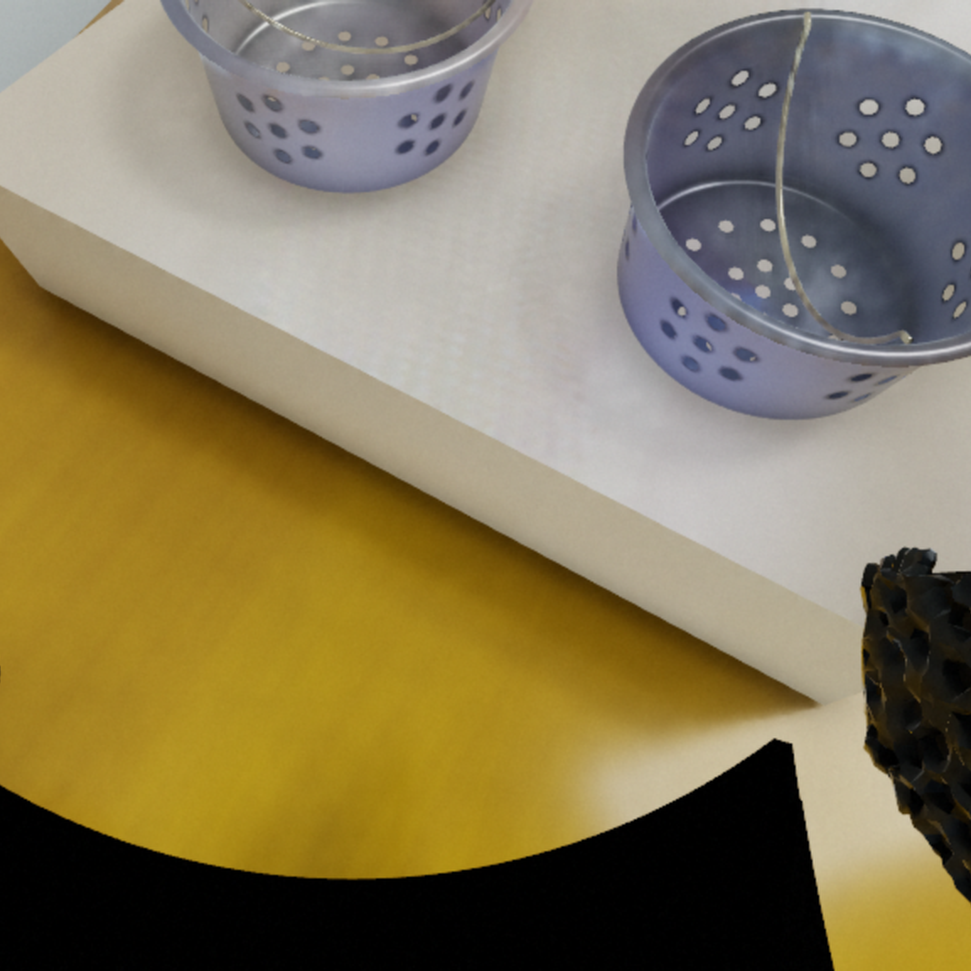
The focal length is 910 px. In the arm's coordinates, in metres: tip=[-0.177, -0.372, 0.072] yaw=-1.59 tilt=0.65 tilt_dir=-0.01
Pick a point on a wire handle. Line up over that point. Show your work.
Wire handle: pixel (779, 221)
Where the gripper would land: (389, 756)
Error right in the image: about 0.075 m
Error up in the image: about 0.091 m
Image right, in the arm's axes = (cos(yaw), sin(yaw)) = (cos(-1.59), sin(-1.59)) = (-0.019, -1.000)
Image up, in the arm's axes = (-sin(yaw), cos(yaw)) = (1.000, -0.019)
Move = error right * image right + error up * image up = 0.075 * (-0.019, -1.000) + 0.091 * (1.000, -0.019) = (0.090, -0.077) m
Goal = tip + move = (-0.177, -0.372) + (0.090, -0.077) = (-0.087, -0.449) m
Distance to move = sqrt(0.090^2 + (-0.077)^2) = 0.118 m
Already lined up (within 0.02 m)? 0.118 >= 0.02, so no
